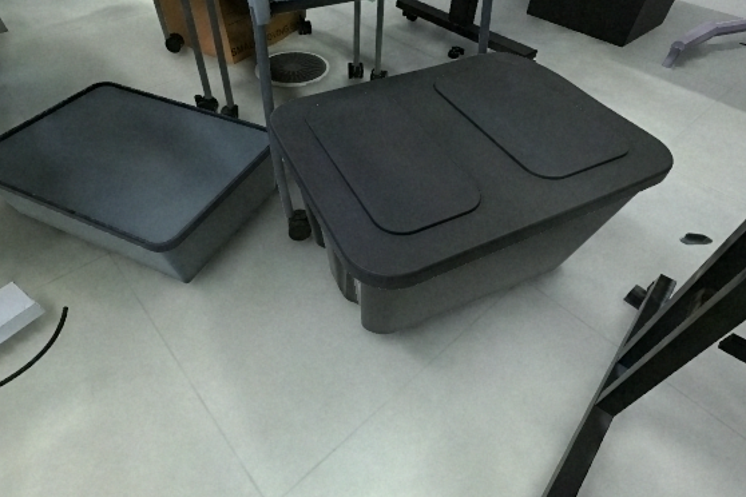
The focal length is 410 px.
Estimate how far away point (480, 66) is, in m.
0.796
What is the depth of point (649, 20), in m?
1.585
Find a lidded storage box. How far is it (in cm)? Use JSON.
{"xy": [400, 195], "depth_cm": 55.8}
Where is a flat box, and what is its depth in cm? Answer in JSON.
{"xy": [182, 187], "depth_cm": 78.9}
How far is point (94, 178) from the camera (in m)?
0.801
